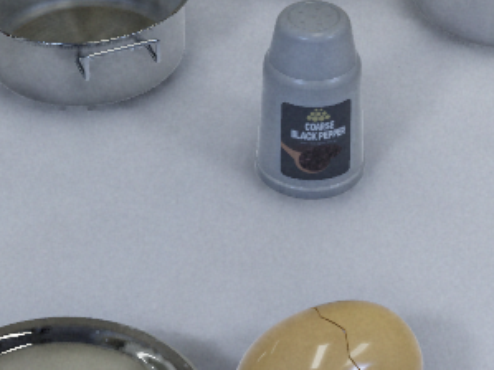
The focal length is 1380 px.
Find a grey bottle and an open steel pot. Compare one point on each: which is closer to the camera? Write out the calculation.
Grey bottle: at (316, 147), depth ≈ 52.8 cm
Open steel pot: at (118, 22), depth ≈ 64.5 cm
Comparison: 52.8 < 64.5
Closer: grey bottle
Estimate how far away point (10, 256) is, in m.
0.517
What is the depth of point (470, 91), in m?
0.601
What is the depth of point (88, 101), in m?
0.586
